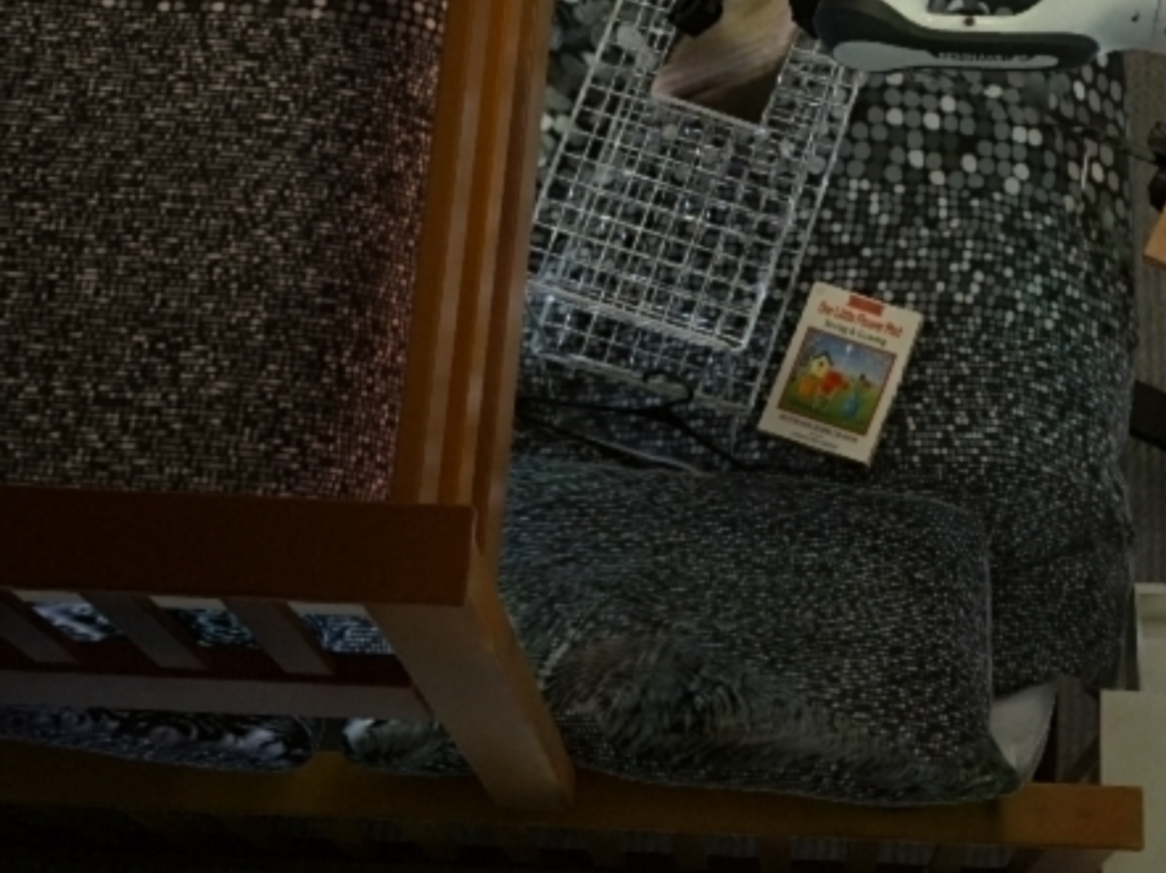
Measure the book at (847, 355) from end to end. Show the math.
Actual size ≈ 19.5 cm
Edges: (812, 450), (869, 298)
Size in the image = √((869 - 812)² + (450 - 298)²) = 162 px
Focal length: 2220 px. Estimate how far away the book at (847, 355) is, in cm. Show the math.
Distance from the camera = focal length · actual size / size in the image = 2220 · 19.5 / 162 = 267.2 cm
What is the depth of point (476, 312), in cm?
161.9
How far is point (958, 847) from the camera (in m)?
2.419
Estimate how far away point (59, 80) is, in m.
1.655
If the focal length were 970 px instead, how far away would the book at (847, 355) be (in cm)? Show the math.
Distance from the camera = focal length · actual size / size in the image = 970 · 19.5 / 162 = 116.8 cm
